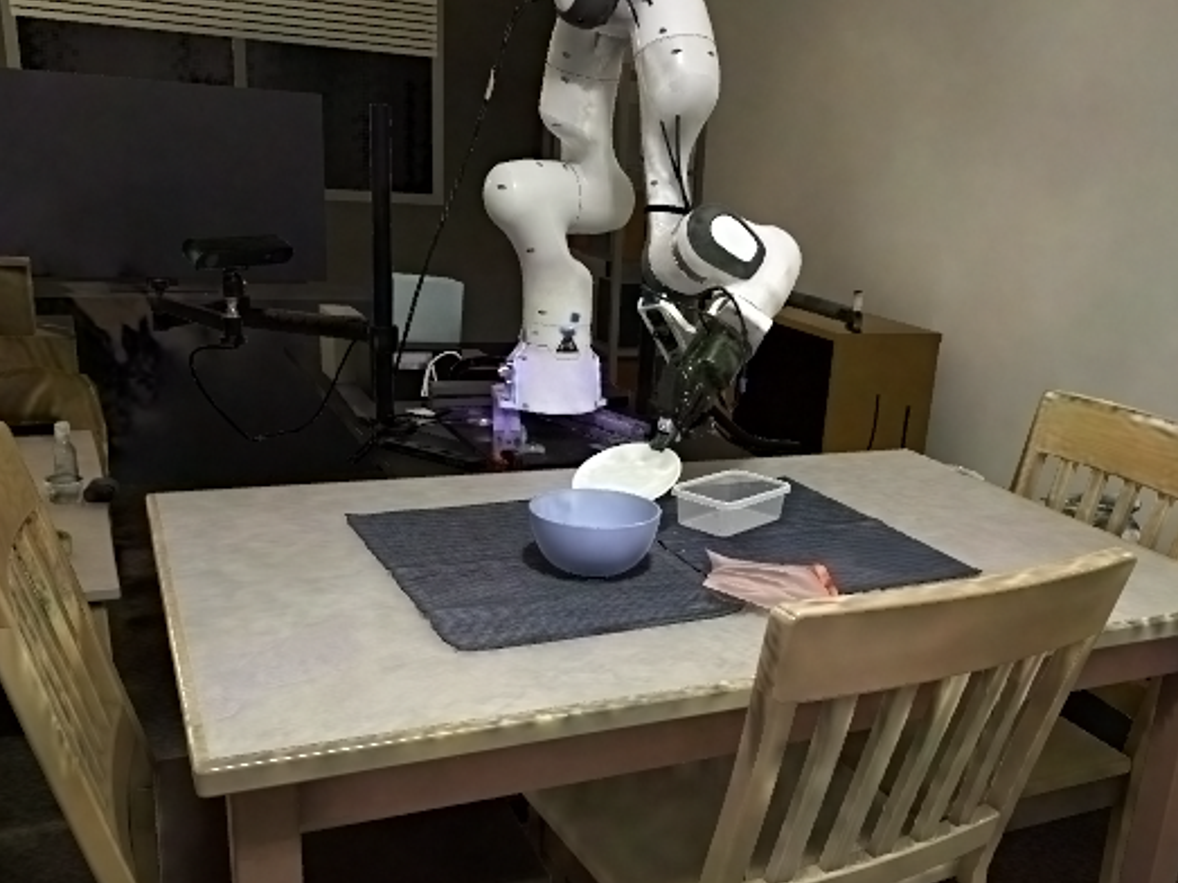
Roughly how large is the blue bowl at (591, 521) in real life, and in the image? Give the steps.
Actual size ≈ 13.3 cm
Edge pixels: (534, 533), (655, 533)
Size in pixels = 655 − 534 = 121 px
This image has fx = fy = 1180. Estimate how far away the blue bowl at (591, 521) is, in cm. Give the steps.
Distance = focal length × actual size ÷ size in pixels = 1180 × 13.3 ÷ 121 = 129.7 cm
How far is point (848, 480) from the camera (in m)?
1.814
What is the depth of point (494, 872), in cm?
129.4
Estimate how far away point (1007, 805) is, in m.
1.302
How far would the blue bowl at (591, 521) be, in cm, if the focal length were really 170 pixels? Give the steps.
Distance = focal length × actual size ÷ size in pixels = 170 × 13.3 ÷ 121 = 18.7 cm
